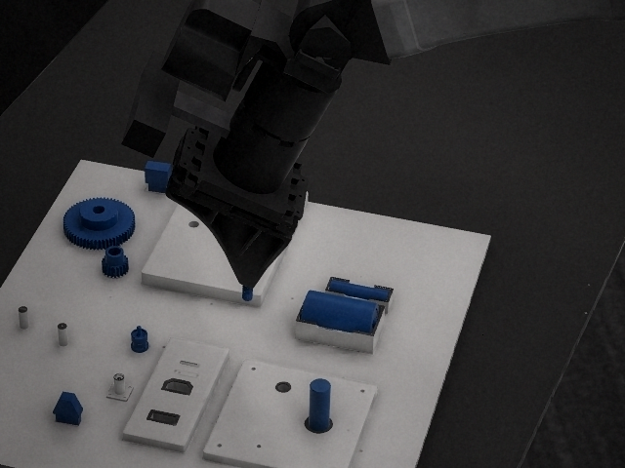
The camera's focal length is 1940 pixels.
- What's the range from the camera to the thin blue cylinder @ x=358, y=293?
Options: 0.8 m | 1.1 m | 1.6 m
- 1.6 m
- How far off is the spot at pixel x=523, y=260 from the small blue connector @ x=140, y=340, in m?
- 0.4 m.
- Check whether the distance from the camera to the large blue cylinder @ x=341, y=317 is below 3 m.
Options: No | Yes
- Yes
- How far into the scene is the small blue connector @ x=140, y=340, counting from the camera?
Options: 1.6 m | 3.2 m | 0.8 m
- 1.6 m
